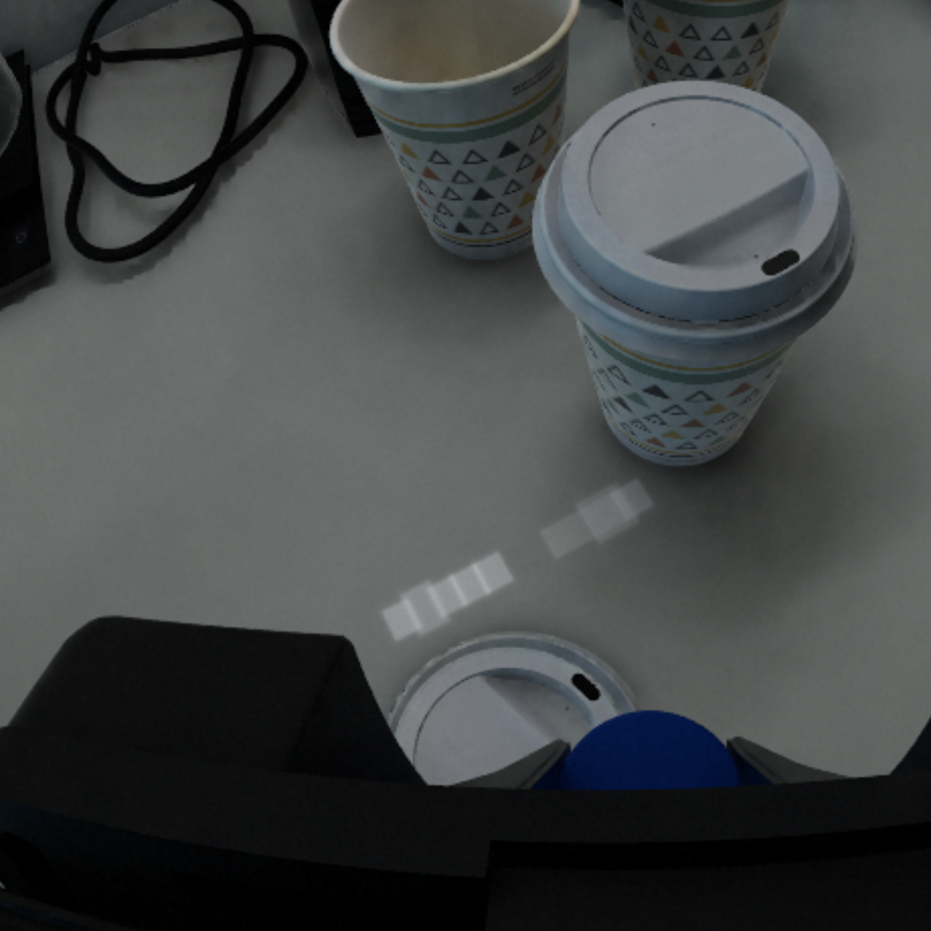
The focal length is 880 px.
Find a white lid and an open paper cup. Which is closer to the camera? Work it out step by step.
White lid: pixel (674, 251), depth ~ 22.1 cm
Open paper cup: pixel (454, 120), depth ~ 28.6 cm
Depths: 22.1 < 28.6
Closer: white lid
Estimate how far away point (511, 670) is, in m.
0.269
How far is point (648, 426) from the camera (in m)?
0.287
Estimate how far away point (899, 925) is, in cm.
2.9
